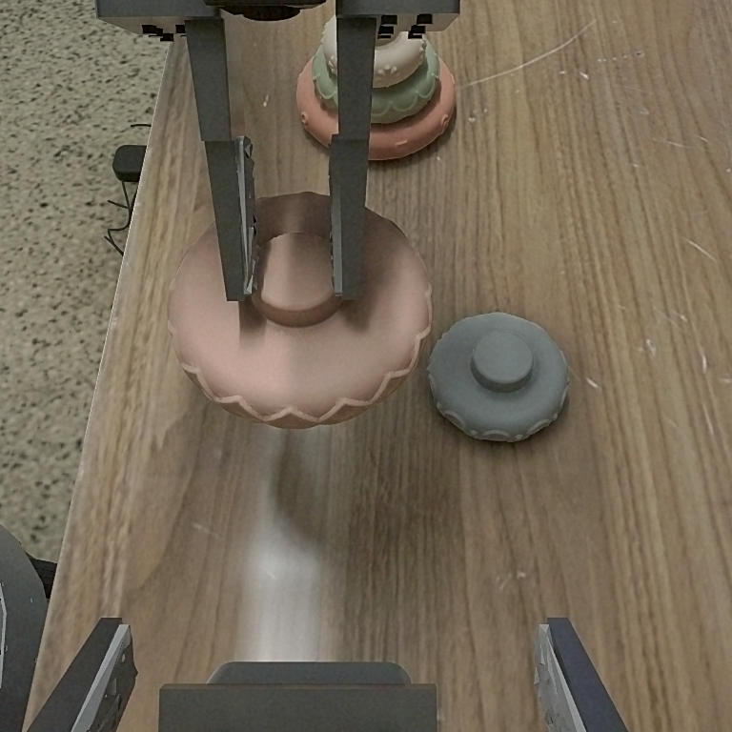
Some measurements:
How much left-right adjustment before the fingers are lined up with the blue gray ring at (509, 390)? Answer: 2.6 inches to the right
Quick one: fingertip distance to the spot at (518, 631)? Answer: 6.3 inches
sideways offset the spot at (486, 619) vs gripper Answer: 2.1 inches to the right
